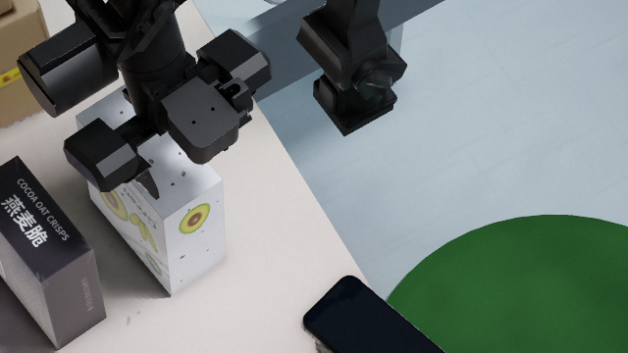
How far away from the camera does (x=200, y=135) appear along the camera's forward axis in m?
1.419

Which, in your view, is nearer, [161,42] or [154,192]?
[161,42]

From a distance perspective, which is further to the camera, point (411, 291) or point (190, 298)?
point (411, 291)

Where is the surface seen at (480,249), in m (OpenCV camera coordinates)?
(0.199, 0.088, 2.085)

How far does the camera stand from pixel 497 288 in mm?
2058

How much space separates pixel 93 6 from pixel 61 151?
1.379 ft

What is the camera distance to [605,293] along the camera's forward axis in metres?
2.057

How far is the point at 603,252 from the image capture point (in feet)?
6.844

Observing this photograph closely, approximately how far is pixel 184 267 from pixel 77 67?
13.56 inches

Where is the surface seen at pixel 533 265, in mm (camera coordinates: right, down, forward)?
(262, 106, 2074)

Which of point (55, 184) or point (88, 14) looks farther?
point (55, 184)

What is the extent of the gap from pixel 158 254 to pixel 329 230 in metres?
0.188

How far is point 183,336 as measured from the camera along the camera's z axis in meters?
1.672

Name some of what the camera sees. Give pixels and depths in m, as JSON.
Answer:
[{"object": "black snack box", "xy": [46, 237], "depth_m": 1.551}]

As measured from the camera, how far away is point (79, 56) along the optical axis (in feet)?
4.492

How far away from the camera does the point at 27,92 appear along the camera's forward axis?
1752 millimetres

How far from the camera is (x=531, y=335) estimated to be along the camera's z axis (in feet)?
6.649

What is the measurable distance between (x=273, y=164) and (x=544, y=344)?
452 mm
